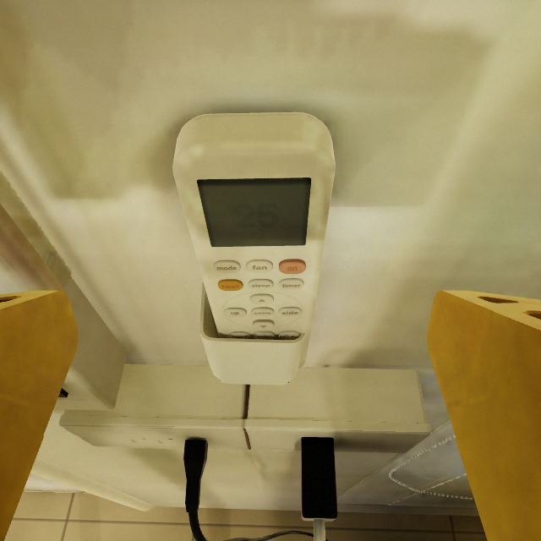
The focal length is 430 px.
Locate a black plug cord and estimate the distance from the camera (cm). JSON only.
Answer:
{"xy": [199, 453], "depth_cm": 29.9}

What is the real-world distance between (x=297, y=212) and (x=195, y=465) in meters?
0.233

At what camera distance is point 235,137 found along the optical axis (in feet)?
0.377

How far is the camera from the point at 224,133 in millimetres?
116

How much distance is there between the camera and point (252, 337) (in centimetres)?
21.1

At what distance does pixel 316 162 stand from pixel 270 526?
1.465m

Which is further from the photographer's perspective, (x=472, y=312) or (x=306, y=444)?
(x=306, y=444)

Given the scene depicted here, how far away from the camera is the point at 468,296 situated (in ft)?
0.263

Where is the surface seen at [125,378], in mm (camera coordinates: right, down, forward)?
(-103, 76, 303)

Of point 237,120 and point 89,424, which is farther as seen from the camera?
point 89,424

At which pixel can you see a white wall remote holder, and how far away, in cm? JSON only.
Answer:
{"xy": [272, 353], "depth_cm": 21.5}

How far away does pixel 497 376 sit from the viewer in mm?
67

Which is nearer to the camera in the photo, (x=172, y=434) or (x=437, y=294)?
(x=437, y=294)

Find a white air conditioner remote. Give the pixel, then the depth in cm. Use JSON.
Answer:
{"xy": [268, 244], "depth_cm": 14.7}

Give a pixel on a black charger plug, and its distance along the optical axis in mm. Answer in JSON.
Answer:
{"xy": [314, 510], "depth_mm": 269}

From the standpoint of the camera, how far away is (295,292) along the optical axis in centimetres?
17.5

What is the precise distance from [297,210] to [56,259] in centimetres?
12.5

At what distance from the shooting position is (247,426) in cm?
28.2

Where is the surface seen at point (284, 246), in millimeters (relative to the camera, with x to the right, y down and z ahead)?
(5, -8, 148)

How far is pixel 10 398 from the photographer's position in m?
0.072

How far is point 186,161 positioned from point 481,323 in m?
0.083
